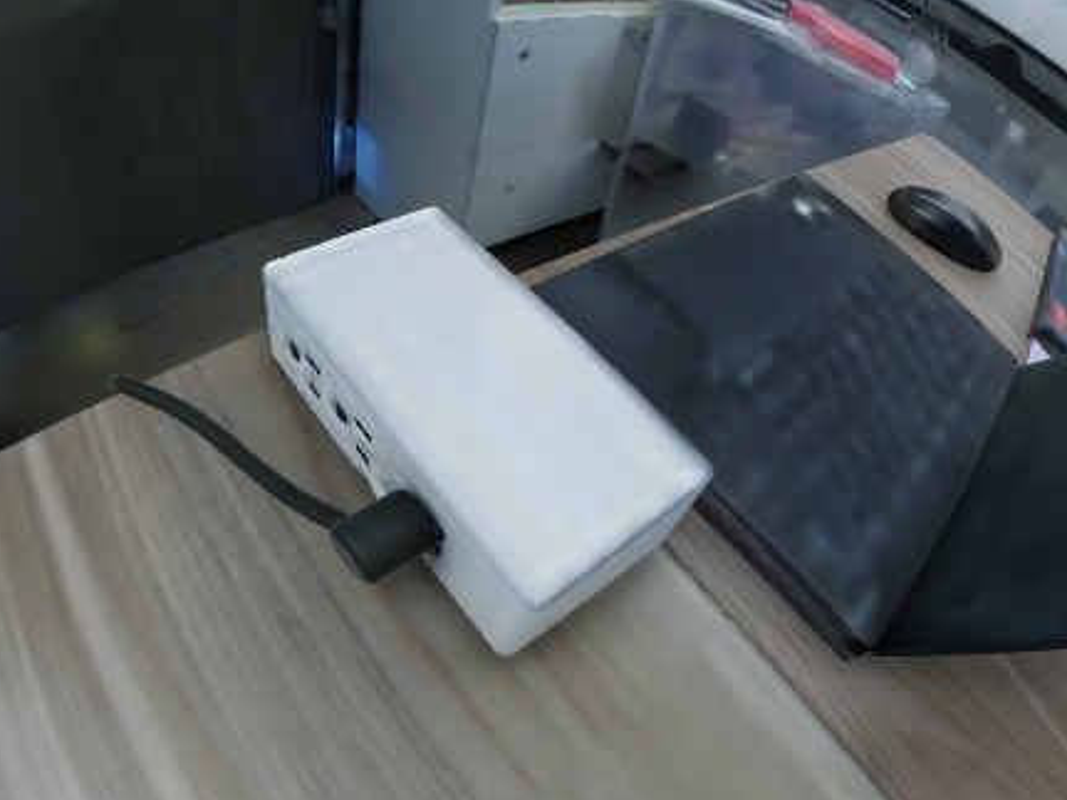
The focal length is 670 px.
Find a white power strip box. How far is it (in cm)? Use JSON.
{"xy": [471, 382], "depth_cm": 18.7}
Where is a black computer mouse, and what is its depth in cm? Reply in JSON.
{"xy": [954, 221], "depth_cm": 41.8}
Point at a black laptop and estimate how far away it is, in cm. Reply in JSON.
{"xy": [969, 454], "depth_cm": 27.9}
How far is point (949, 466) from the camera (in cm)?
27.2
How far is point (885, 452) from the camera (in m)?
0.274
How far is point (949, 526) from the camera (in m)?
0.252
